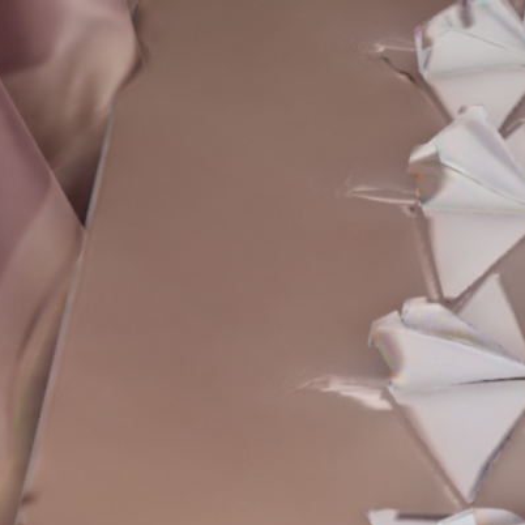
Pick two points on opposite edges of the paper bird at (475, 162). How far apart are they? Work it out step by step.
Physical size ≈ 6.9 cm
Endpoints: (459, 109), (503, 255)
Apparent size = sqrt((503 - 459)^2 + (255 - 109)^2) = 152 px
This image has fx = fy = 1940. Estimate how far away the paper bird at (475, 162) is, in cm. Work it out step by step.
Depth = focal length * physical size / apparent size = 1940 * 6.9 / 152 = 88.1 cm
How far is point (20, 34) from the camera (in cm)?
104.4
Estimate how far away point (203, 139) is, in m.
1.032
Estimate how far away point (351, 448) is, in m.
0.810
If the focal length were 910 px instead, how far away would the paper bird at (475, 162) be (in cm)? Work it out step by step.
Depth = focal length * physical size / apparent size = 910 * 6.9 / 152 = 41.3 cm
